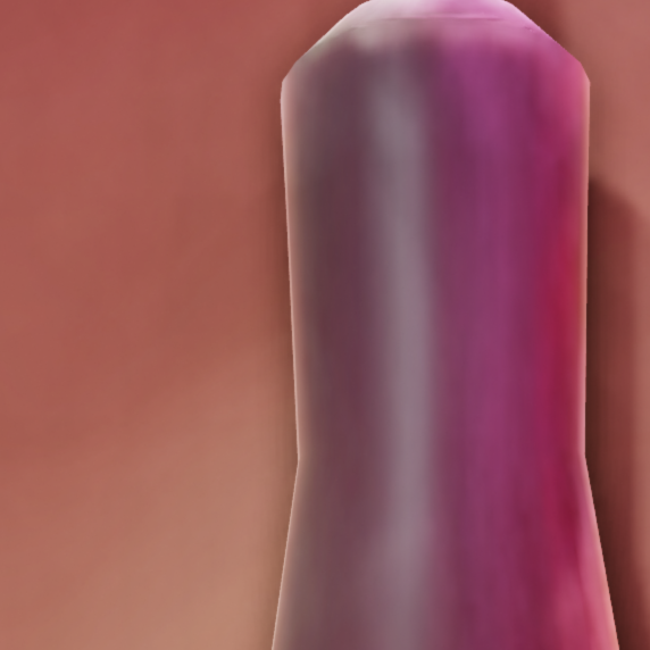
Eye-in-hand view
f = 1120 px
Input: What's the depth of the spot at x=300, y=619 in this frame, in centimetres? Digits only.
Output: 8.9
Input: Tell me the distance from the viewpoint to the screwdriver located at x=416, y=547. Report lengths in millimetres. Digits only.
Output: 85
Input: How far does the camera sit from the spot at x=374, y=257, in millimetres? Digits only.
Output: 93
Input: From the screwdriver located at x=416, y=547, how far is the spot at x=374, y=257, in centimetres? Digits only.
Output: 2.4
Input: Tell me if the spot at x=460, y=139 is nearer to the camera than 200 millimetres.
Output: yep
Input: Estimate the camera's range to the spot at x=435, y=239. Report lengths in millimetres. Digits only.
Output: 91
